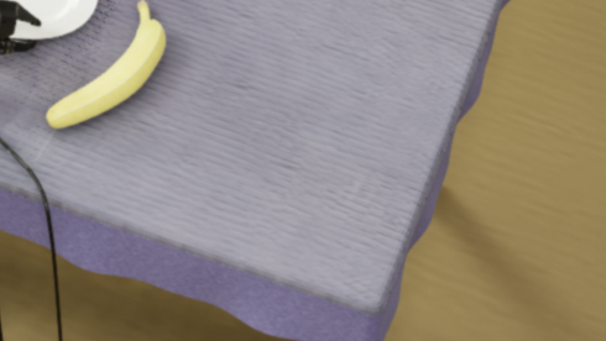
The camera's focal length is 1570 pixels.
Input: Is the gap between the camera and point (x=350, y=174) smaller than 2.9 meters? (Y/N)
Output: Y
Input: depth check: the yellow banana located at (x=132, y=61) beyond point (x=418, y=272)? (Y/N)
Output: N
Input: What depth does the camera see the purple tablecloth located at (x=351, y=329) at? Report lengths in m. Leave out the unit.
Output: 1.83
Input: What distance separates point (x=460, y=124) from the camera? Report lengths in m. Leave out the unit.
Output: 2.92
